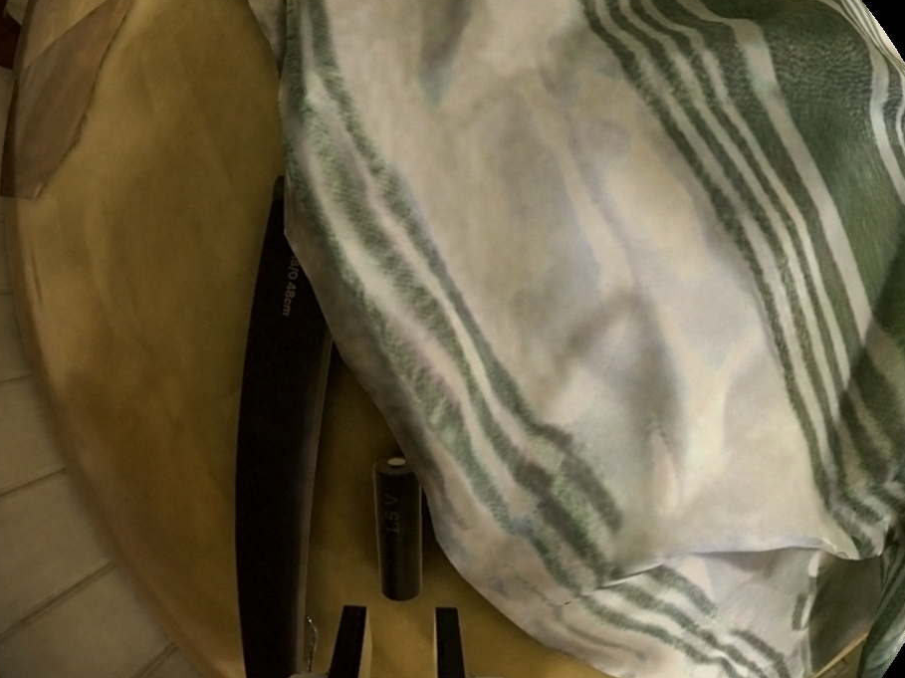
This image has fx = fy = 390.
The long black bar lies ahead of the gripper tips, along the gripper axis, by 0.7 inches.
In this image, the point at [89, 523] sits on the gripper's left.
The point at [500, 213] lies at roughly 3.9 inches from the camera.
Measured from the fingertips, the point at [565, 287] is 4.3 inches away.
In the eye-in-hand camera, the up/down gap between the gripper's aim and the long black bar is 1.6 inches up.
Compared with the fingertips, the long black bar sits off to the side by 1.4 inches to the left.
You point straight at the point at [500, 213] after moving 1.0 inches to the right and 4.7 inches up.
